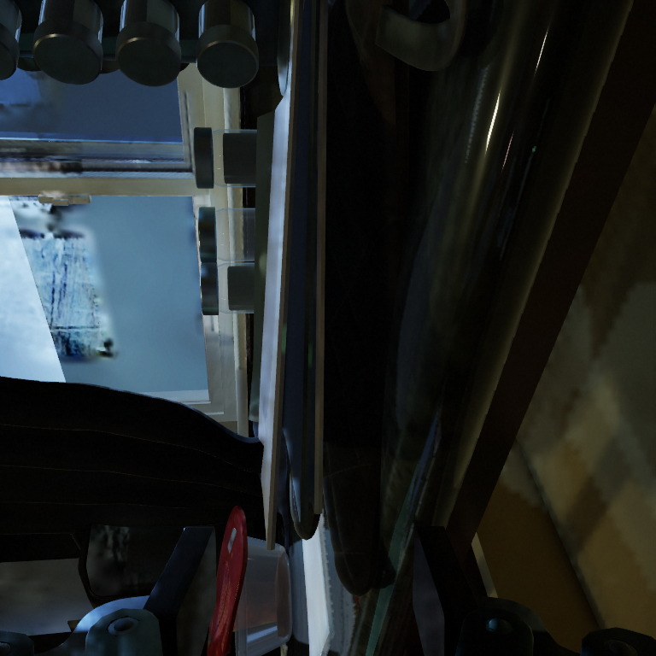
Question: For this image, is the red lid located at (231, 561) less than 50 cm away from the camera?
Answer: No

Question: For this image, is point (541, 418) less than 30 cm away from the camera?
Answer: No

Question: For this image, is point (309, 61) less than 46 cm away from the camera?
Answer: Yes

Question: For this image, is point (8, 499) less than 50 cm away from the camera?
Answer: No

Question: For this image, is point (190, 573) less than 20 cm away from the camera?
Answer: Yes

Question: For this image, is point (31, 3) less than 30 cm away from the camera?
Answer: No

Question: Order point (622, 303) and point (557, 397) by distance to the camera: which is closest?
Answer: Point (622, 303)

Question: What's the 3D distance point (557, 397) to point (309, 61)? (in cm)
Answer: 30.7 cm

